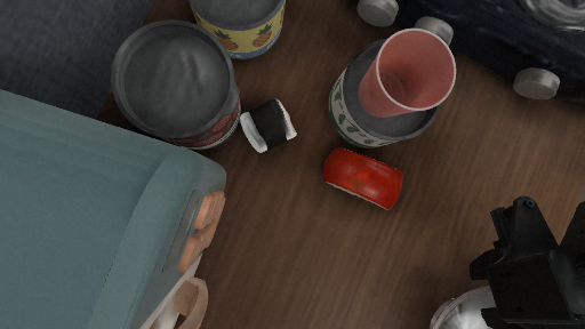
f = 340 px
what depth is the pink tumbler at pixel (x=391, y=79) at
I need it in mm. 223
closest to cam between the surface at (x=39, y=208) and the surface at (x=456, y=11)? surface at (x=39, y=208)
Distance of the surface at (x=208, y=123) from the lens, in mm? 177
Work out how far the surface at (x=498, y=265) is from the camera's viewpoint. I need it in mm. 177
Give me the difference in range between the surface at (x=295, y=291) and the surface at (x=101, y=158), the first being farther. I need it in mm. 149
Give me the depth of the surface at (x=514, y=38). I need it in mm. 237
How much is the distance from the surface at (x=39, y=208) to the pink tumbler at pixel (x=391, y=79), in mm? 199
